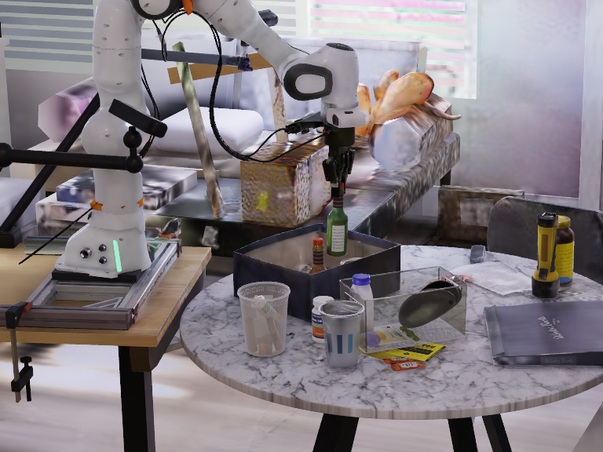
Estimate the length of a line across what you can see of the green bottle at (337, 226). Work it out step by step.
Actual size ≈ 14.2 cm
Endpoints: (337, 197), (337, 256)
Size in the image = 256 - 197 = 59 px
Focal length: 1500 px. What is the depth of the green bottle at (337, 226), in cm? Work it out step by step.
Distance = focal length * actual size / size in the image = 1500 * 14.2 / 59 = 361.0 cm
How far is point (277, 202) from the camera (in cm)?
524.0
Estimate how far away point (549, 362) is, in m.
3.185
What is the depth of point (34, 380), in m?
5.034
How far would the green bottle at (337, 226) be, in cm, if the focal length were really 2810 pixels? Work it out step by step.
Distance = focal length * actual size / size in the image = 2810 * 14.2 / 59 = 676.3 cm
